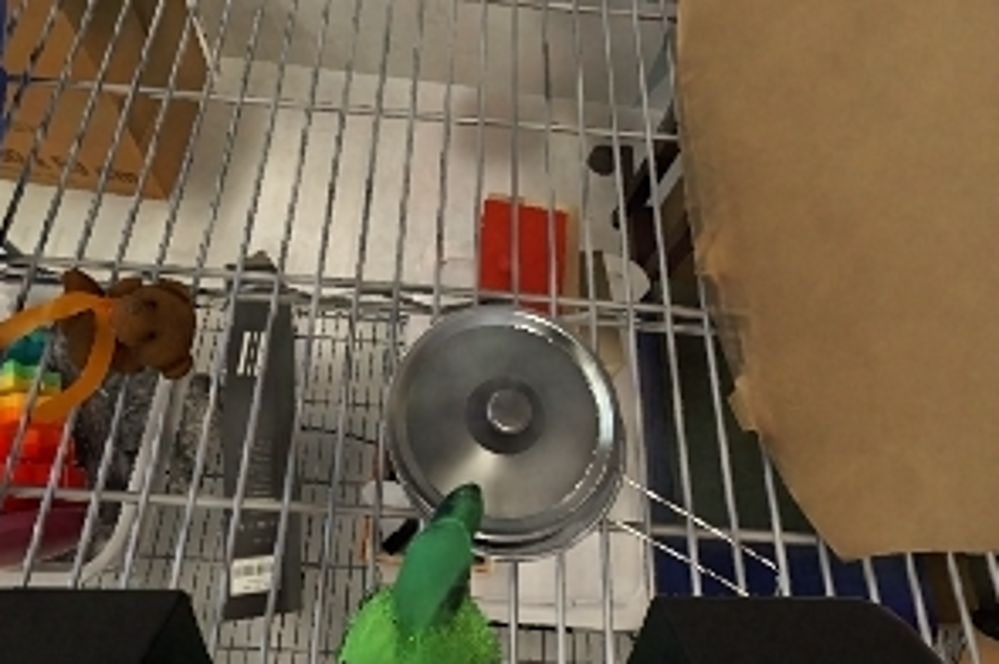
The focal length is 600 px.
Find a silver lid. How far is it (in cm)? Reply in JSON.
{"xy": [441, 421], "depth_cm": 24.4}
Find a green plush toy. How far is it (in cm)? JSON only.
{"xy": [424, 628], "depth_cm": 12.9}
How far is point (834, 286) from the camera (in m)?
0.27
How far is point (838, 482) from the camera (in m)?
0.26
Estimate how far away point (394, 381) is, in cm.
24.6
